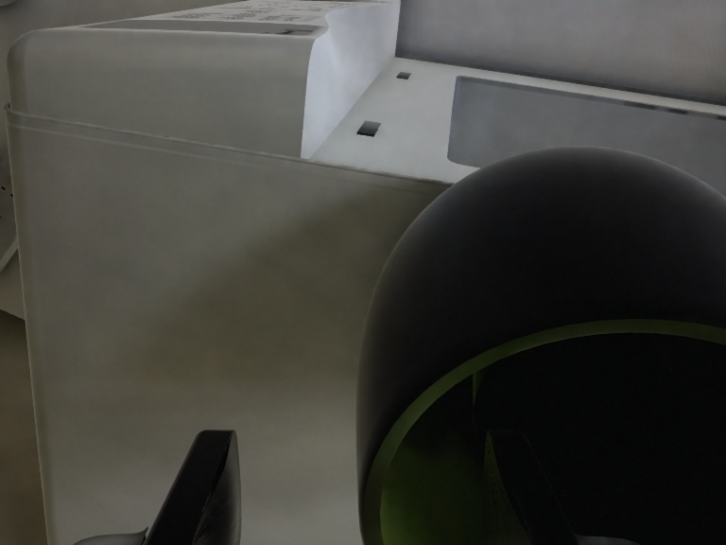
From the viewpoint of this photo, the surface at (510, 392) is 141 mm away.
Seen from the camera, the surface at (119, 224) lies at a depth of 232 mm.
In this image, the depth of the surface at (676, 416) is roughly 138 mm.
Relative to the camera, the surface at (217, 69) sits at a depth of 207 mm.
Out of the surface at (569, 423) and the surface at (504, 440), closest to the camera is the surface at (504, 440).
The range from the camera to the surface at (494, 263) is 121 mm.
